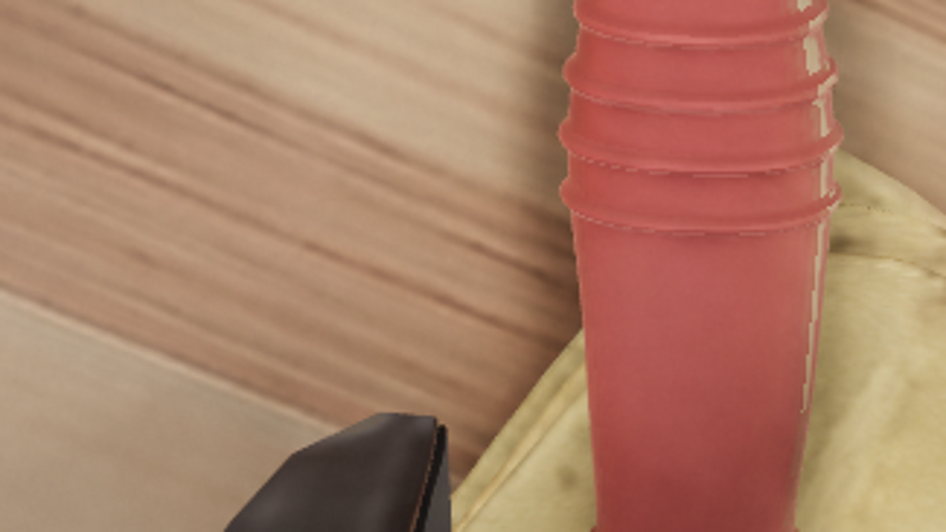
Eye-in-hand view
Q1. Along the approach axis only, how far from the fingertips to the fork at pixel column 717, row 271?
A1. About 1.2 cm

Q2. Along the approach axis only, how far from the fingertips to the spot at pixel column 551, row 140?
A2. About 2.7 cm

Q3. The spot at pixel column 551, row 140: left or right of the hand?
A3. Left

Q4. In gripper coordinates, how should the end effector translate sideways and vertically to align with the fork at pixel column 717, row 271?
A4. 0.2 cm to the right, 1.5 cm up

